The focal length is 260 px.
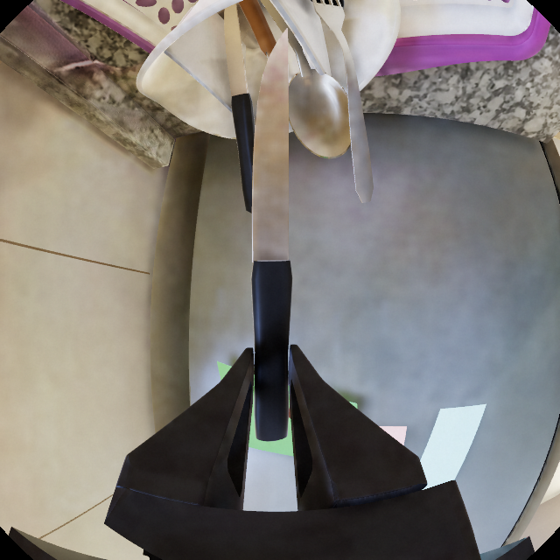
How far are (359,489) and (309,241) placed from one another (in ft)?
0.835

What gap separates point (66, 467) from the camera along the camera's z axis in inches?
6.13

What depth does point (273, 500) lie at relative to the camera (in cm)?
24.6

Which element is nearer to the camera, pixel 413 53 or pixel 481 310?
pixel 413 53

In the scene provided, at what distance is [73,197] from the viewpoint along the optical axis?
0.657ft

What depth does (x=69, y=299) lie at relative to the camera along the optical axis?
204 millimetres

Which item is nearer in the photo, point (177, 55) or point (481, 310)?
point (177, 55)

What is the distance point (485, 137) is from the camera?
0.235 metres

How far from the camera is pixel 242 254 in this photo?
0.290 metres

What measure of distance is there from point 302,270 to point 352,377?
125 mm

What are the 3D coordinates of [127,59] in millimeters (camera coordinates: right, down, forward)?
(-160, -231, 164)

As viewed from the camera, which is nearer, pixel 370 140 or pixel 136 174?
pixel 370 140

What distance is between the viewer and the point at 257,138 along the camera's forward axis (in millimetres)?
85

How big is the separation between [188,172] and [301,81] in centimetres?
25.4

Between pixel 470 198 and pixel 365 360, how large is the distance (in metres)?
0.228

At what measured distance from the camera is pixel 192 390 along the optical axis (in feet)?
0.938

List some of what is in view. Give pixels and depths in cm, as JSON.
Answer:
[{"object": "black handled knife", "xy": [275, 353], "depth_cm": 10.2}]

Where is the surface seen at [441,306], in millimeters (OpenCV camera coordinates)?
(171, 28, 235)
